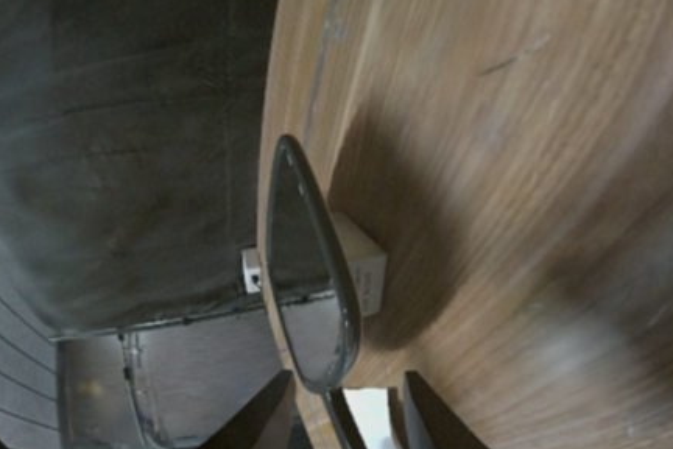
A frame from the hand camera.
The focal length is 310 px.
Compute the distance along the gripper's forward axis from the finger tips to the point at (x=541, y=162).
Projected onto the approach axis, the distance from the fingertips to the point at (x=541, y=162) comes to 0.8 in.
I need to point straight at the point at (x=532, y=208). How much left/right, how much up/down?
Relative to where the gripper currently aims, the point at (x=532, y=208) lies 2.7 in to the right and 2.2 in up.
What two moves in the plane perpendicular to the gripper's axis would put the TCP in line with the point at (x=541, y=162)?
The planar move that aligns the end effector with the point at (x=541, y=162) is 2.7 in to the right and 2.9 in up.
